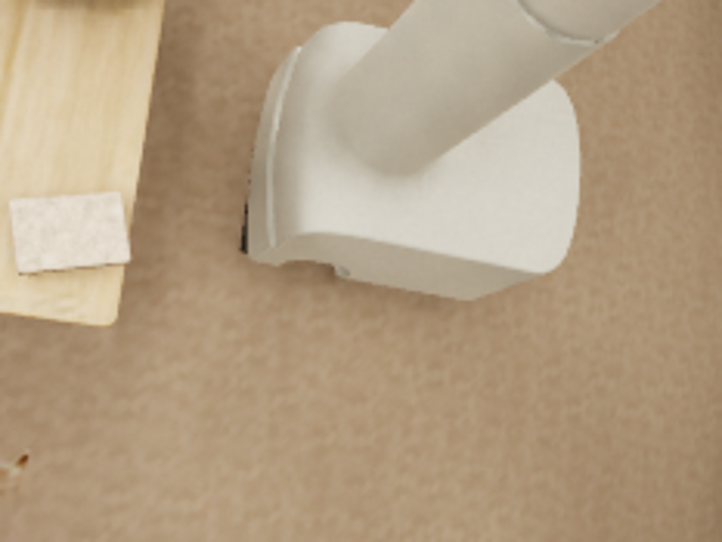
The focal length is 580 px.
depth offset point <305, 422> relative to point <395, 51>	378 mm
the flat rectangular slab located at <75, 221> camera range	517 mm
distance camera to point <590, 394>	1405 mm
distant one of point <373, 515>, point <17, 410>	point <373, 515>
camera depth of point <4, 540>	795 mm
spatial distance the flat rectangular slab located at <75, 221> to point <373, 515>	829 mm
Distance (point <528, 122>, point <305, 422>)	649 mm
